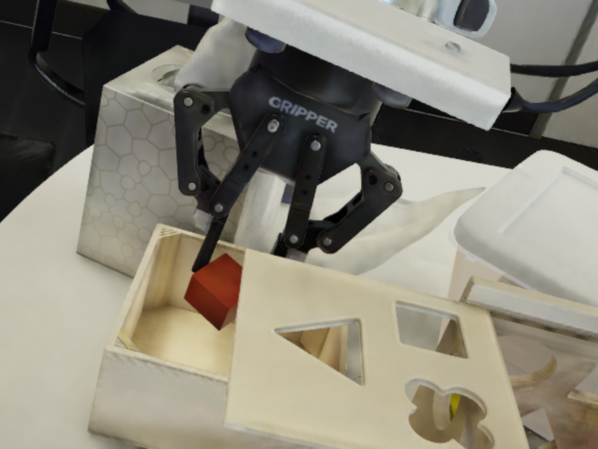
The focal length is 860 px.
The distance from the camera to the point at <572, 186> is 66.0 cm.
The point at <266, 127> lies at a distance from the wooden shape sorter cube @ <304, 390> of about 16.1 cm.
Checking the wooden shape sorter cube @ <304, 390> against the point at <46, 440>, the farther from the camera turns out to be the point at <46, 440>.
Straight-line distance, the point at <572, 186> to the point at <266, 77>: 30.6 cm.
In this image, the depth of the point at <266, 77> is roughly 46.1 cm.
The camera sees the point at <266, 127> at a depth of 46.4 cm.
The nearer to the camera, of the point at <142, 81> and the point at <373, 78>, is the point at <373, 78>.
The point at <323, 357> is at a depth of 56.2 cm.
